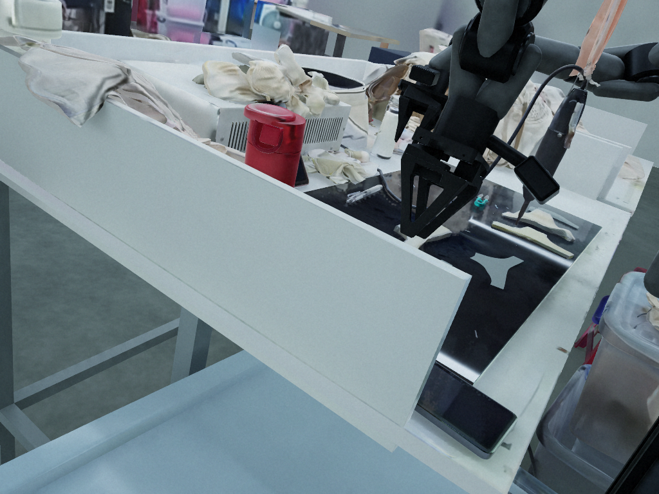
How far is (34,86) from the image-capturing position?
560 mm

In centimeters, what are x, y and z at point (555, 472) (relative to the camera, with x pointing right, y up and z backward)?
(52.9, -52.9, -121.5)

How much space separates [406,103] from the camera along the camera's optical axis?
93.1 centimetres

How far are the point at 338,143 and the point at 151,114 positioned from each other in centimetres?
58.2

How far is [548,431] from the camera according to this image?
1.22m

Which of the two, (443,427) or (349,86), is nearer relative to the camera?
(443,427)

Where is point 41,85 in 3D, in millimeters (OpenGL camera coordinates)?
(-314, 176, -564)

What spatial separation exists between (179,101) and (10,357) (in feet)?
1.95

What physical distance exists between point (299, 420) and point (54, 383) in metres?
0.77

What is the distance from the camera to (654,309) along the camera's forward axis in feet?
3.60

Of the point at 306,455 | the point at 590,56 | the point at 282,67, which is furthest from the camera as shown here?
the point at 282,67

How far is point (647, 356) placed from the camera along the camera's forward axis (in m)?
1.02

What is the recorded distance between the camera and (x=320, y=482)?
52.1 cm

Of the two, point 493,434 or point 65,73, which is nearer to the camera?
point 493,434

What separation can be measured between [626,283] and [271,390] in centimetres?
102.6

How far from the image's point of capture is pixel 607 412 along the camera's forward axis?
3.696 ft

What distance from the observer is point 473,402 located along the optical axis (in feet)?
1.61
